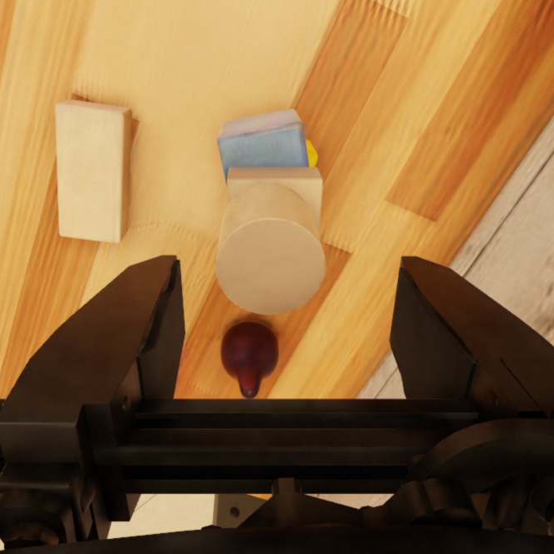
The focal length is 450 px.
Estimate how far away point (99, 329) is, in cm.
7.5
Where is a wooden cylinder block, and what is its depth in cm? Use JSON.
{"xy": [265, 223], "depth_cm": 11.2}
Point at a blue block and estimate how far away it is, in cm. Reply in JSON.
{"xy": [245, 149], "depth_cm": 14.9}
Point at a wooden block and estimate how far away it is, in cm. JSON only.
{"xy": [312, 193], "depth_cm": 14.0}
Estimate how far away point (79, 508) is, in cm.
6.0
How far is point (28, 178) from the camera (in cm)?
21.4
